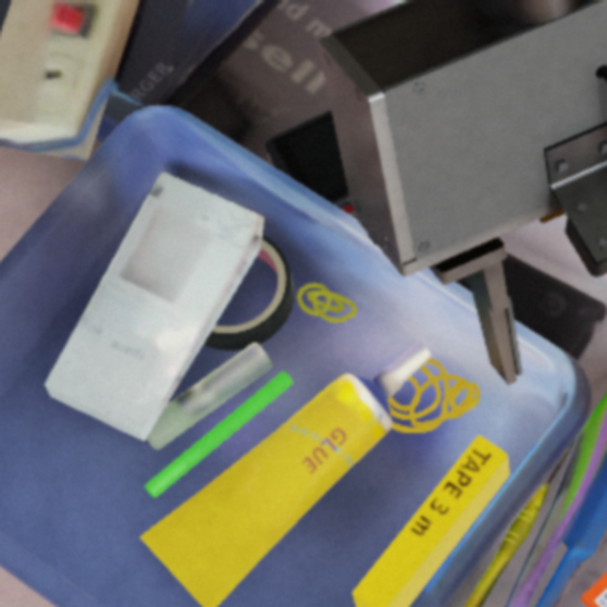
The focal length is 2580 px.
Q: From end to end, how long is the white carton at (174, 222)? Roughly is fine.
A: Around 0.11 m.
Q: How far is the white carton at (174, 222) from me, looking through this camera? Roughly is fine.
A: Around 1.15 m.
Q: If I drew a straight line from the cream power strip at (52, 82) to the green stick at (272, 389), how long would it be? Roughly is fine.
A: Around 0.17 m.
